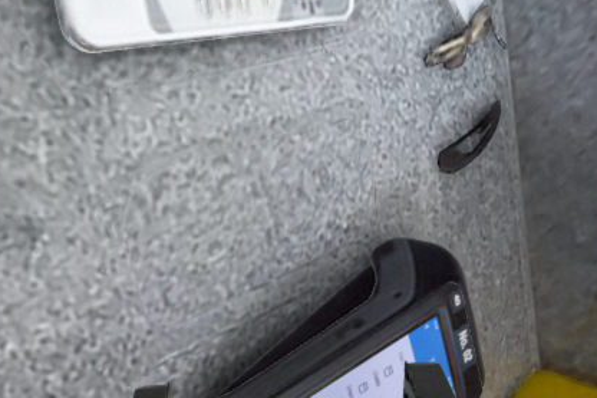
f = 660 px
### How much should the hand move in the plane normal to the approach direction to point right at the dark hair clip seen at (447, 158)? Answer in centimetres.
It's 10.9 cm to the right and 2.2 cm down.

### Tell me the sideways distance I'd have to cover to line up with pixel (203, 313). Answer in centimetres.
It's 2.8 cm to the left.

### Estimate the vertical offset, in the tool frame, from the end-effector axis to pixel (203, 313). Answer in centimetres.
For the arm to point straight at pixel (203, 313), its up/down shift in the tool frame is 4.7 cm down.

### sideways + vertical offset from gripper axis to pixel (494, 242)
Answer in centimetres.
To line the gripper up with pixel (494, 242) in its own frame, it should move 15.4 cm to the right and 9.0 cm down.

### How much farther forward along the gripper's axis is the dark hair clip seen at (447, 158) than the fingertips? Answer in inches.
Something like 8.5 in.

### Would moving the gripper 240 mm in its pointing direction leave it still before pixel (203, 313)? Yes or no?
no

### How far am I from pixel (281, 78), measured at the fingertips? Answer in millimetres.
About 163 mm.

